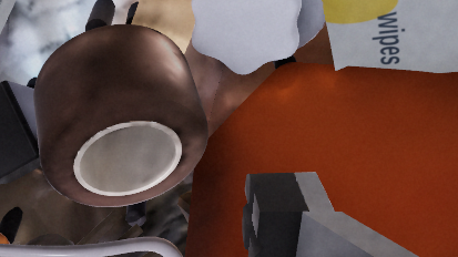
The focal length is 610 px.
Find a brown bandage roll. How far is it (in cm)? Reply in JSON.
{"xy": [132, 101], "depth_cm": 15.2}
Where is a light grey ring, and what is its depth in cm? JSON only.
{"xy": [164, 250], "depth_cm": 19.5}
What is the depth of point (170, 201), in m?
0.23
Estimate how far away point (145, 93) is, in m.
0.15
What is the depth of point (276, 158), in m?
0.18
